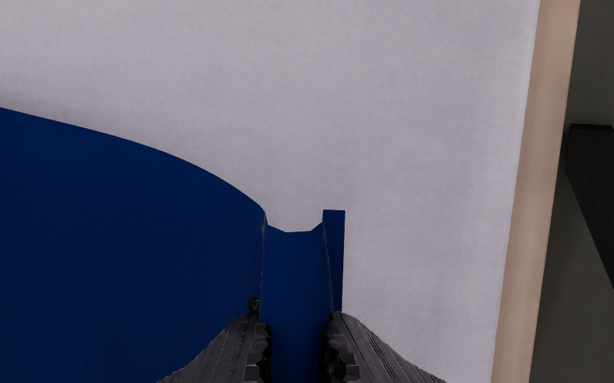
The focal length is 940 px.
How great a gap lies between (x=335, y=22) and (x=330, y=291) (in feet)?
0.29

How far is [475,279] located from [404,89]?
50 mm

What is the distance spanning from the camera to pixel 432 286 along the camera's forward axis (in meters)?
0.22

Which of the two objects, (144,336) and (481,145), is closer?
(144,336)

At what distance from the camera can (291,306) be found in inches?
4.78

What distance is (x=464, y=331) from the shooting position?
0.23m

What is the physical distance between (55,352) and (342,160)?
7.4cm

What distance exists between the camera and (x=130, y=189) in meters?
0.16

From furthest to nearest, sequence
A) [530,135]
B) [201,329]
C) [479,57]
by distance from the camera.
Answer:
1. [530,135]
2. [479,57]
3. [201,329]

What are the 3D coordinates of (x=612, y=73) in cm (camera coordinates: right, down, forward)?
(28.4, -11.0, 88.3)

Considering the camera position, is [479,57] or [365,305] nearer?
[479,57]

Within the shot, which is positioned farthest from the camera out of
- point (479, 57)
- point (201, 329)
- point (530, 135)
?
point (530, 135)

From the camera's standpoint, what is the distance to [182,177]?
0.15 meters

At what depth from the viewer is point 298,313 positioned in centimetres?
12.1

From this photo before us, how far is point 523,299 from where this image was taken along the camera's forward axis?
9.61 inches

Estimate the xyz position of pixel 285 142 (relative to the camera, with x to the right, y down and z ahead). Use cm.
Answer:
(-0.5, -1.1, 21.0)

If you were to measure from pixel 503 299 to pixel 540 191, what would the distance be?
0.103ft

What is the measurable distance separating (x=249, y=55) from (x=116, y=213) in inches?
2.10

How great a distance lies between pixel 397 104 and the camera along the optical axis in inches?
8.05

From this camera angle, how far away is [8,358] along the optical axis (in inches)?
7.88

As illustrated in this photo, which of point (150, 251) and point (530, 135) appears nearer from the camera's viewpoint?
point (150, 251)

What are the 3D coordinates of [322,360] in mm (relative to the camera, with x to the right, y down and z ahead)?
(2, 22, 121)

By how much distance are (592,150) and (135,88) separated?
699 mm
